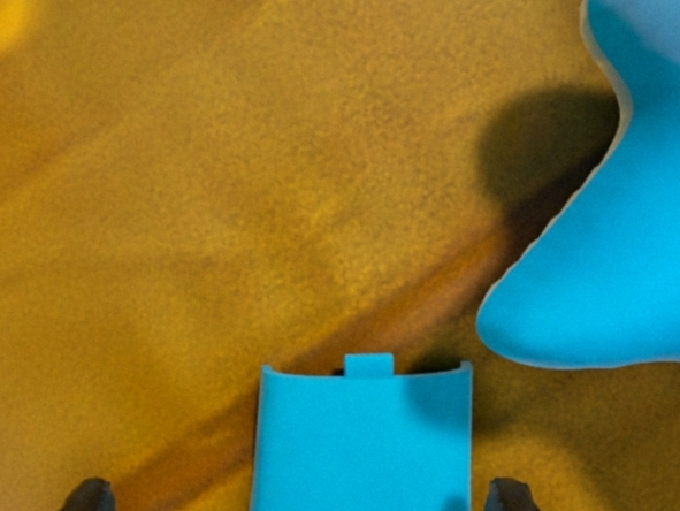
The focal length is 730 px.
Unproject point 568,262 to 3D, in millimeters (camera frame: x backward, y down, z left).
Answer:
(-88, 1, -27)

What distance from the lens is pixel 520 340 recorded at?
8.8cm

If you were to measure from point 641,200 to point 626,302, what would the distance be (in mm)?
12

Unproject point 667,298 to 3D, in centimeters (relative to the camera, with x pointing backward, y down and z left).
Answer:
(-8.2, 0.5, -3.6)

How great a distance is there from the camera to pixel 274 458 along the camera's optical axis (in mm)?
122

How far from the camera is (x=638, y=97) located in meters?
0.094

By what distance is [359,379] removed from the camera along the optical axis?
0.389 feet

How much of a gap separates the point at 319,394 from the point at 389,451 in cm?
1.5

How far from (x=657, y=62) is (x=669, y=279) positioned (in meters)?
0.026

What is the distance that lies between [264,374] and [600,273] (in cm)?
6.0

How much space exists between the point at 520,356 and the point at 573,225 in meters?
0.017

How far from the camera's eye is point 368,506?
0.121 meters

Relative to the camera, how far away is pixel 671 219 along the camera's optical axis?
84mm

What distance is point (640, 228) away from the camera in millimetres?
85

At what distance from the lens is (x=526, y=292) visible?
0.089m

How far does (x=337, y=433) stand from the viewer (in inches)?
4.71

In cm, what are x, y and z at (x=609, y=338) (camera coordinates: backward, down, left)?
(-8.5, 0.9, -3.0)
